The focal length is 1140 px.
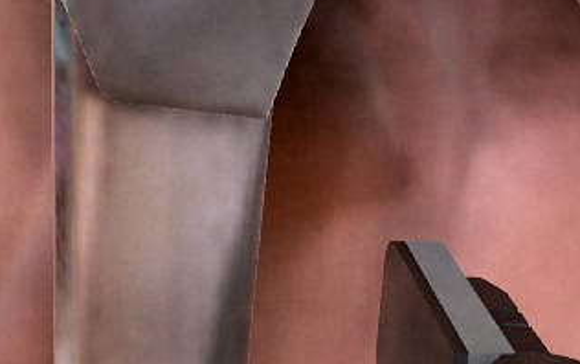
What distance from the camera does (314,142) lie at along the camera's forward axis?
0.544 ft

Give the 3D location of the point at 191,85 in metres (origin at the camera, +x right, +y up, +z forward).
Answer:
(-0.011, 0.011, 0.131)

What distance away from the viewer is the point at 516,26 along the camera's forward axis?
0.526 ft

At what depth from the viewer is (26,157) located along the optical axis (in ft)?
0.525

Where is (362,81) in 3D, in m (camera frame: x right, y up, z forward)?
(0.010, 0.014, 0.161)

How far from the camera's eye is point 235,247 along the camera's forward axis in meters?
0.149

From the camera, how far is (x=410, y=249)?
0.490 feet

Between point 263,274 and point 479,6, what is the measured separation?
0.171 feet

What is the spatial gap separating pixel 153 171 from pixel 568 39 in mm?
63

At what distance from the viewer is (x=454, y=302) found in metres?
0.134

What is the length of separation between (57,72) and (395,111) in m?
0.052

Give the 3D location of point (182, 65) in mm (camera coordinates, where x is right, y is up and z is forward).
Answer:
(-12, 13, 129)

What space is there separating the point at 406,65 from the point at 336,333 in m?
0.049

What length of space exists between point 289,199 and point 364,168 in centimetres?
1.2

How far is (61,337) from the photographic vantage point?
0.513 ft

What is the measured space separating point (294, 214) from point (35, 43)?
47 mm

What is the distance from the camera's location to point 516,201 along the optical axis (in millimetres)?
176

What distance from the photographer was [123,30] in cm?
12.6
